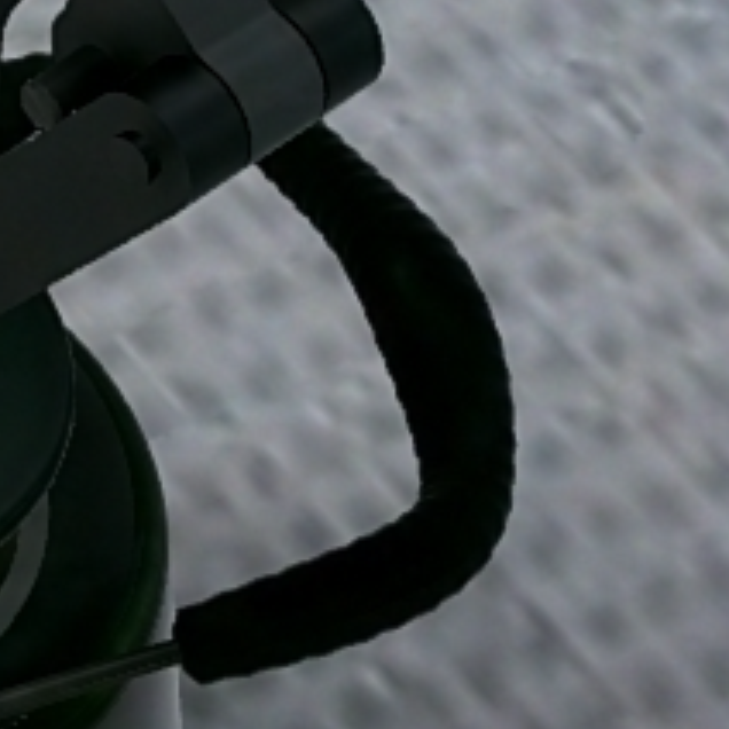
- the surface at [692, 686] depth estimate (centimetres): 74.5
- the surface at [428, 404] depth estimate (centimetres): 66.5
- the surface at [517, 290] depth estimate (centimetres): 78.1
- the surface at [70, 379] depth estimate (centimetres): 66.0
